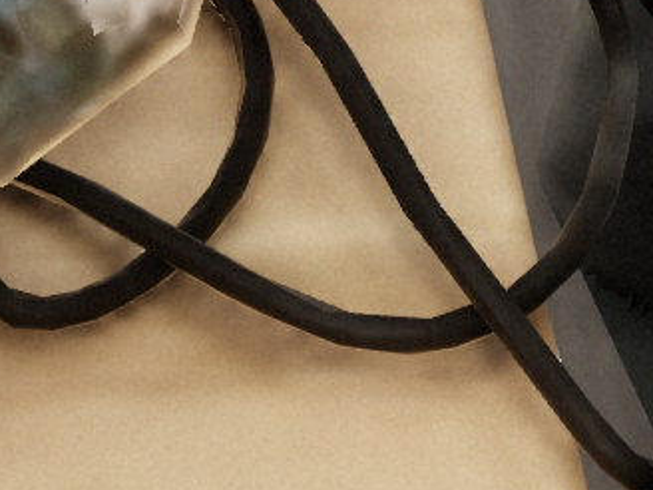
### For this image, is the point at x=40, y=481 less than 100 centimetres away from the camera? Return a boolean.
true

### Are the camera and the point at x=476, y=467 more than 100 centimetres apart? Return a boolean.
false

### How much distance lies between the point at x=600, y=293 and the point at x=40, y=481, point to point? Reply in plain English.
The point at x=600, y=293 and the point at x=40, y=481 sit about 147.4 centimetres from each other.

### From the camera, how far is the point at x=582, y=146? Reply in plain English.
In this image, the depth of the point at x=582, y=146 is roughly 194.1 centimetres.

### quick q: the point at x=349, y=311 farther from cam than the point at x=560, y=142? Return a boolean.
false

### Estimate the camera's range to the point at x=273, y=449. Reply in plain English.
By my estimate, the point at x=273, y=449 is 56.7 centimetres from the camera.

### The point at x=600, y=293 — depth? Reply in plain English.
The distance from the camera to the point at x=600, y=293 is 203.3 centimetres.

